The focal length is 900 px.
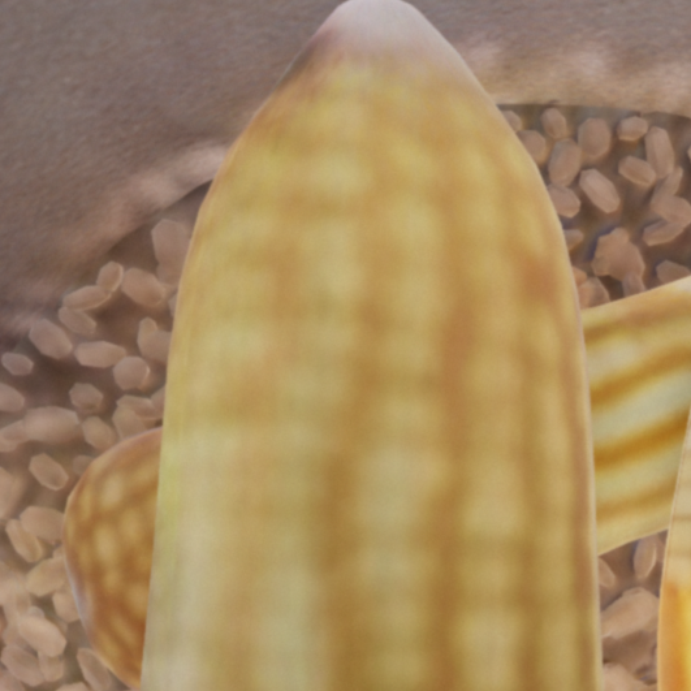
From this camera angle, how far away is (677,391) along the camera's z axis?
142 mm

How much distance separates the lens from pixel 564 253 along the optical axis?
0.299 feet

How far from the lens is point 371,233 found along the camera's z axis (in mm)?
78

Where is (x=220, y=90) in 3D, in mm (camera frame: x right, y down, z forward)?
(-21, -42, 161)

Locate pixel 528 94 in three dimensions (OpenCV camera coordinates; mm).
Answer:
(37, -50, 188)

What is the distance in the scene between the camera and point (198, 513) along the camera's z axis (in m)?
0.081

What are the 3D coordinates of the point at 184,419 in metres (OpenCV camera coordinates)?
(-0.015, 0.007, 0.084)

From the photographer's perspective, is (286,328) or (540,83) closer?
(286,328)

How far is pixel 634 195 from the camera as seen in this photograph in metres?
0.189

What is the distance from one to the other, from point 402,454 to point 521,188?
29 mm

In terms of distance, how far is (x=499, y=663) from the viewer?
7.4 cm

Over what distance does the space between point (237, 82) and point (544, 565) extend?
0.362 feet

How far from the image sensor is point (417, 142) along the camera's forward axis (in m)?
0.082

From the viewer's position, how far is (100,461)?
149 millimetres

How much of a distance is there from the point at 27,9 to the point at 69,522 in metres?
0.074

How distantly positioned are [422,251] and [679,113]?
0.131m

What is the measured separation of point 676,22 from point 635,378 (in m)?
0.060

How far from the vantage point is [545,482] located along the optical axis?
7.9 centimetres
